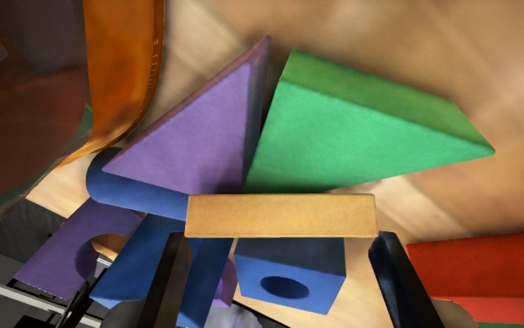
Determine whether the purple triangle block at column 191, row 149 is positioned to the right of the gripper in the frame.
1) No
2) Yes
1)
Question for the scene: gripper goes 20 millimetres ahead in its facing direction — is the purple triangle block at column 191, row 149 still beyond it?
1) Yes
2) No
2)
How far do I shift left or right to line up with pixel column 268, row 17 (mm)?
left 6 millimetres
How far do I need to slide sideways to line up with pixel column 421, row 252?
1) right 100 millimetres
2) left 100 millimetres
1)
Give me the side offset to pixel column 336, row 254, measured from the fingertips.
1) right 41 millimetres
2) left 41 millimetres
1)
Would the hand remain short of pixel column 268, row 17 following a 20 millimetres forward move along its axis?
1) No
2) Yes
2)
